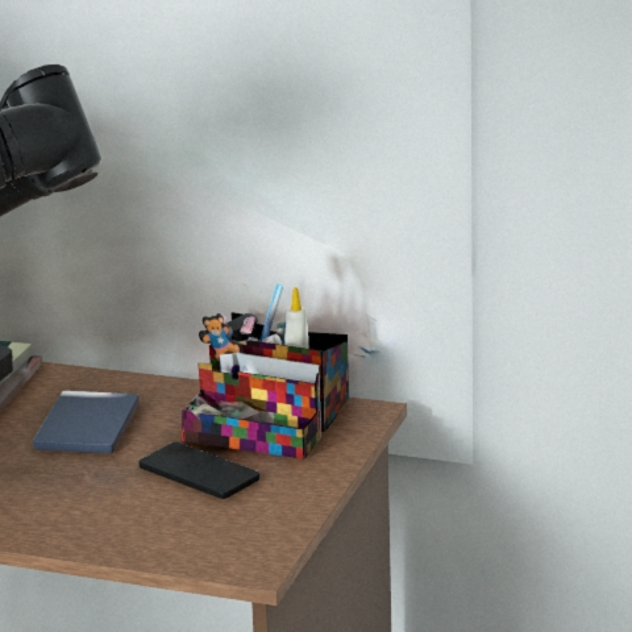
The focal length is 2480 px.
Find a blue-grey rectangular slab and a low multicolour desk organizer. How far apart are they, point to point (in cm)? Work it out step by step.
Blue-grey rectangular slab: pixel (66, 425), depth ≈ 315.0 cm
Low multicolour desk organizer: pixel (279, 407), depth ≈ 311.1 cm
Gap in the image plane ≈ 27.1 cm
Depth gap = 315.0 − 311.1 = 3.9 cm
Total distance = √(gap in the image plane² + depth gap²) = √(27.1² + 3.9²) = 27.4 cm
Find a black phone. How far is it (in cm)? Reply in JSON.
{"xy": [217, 470], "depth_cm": 302.4}
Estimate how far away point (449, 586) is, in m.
3.315
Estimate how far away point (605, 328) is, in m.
3.086
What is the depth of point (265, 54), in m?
3.104
